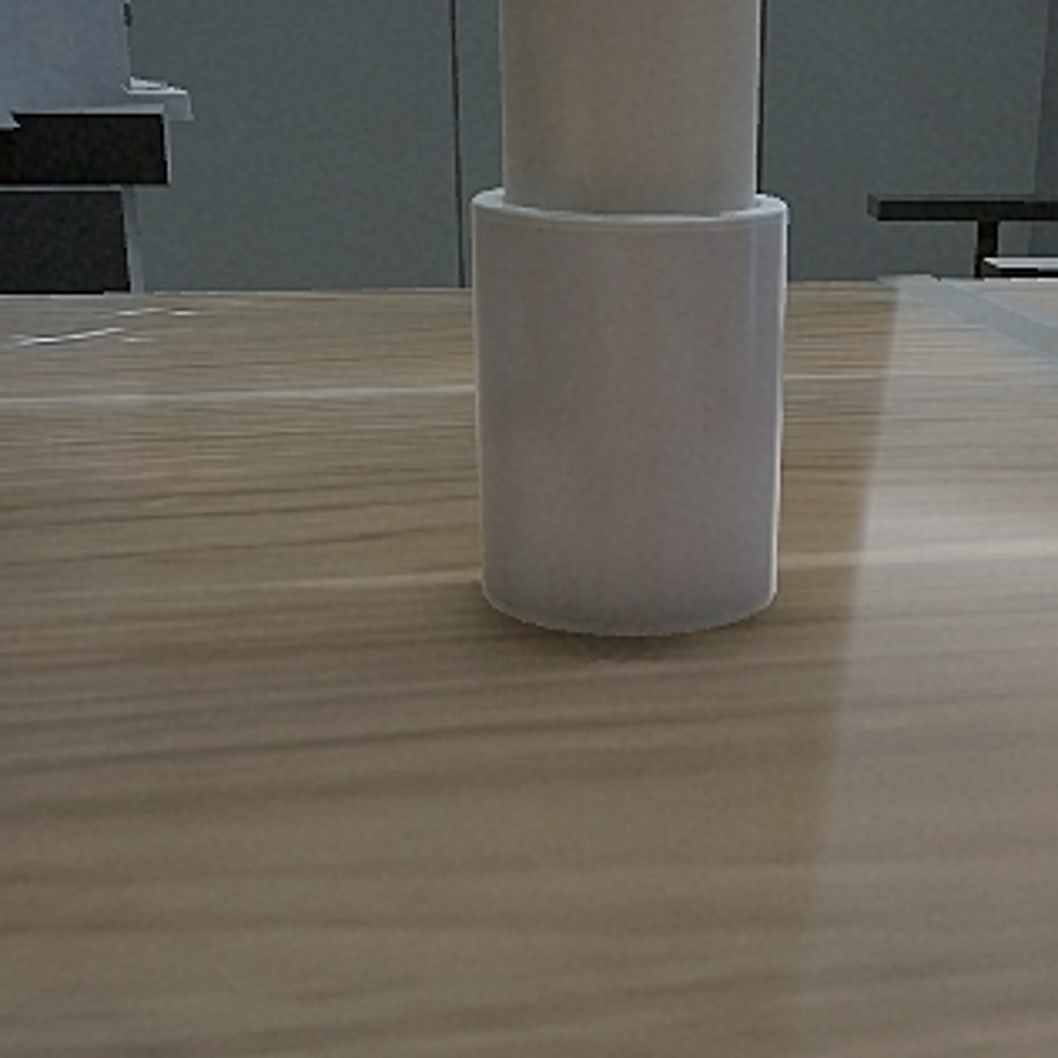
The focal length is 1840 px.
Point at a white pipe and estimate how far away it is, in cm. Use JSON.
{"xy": [644, 313], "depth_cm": 18.5}
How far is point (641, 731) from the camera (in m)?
0.174
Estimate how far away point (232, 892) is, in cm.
14.1
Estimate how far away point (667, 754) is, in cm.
16.9
